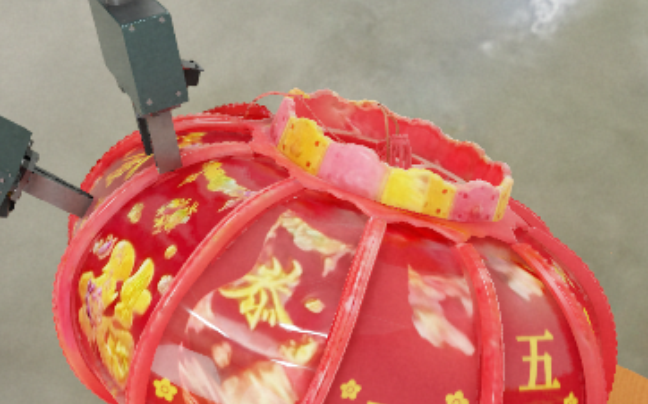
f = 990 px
(1) Guess how far the red lantern @ (280, 313) is from the lens.
Solution: About 33.6 in.
(2) Guess how far the spot at (364, 185) is from the lens.
Solution: About 37.0 in.
(3) Guess how far the spot at (111, 197) is from the lens.
Solution: About 37.3 in.
(4) Guess how far the spot at (330, 292) is from the lens.
Solution: About 34.3 in.
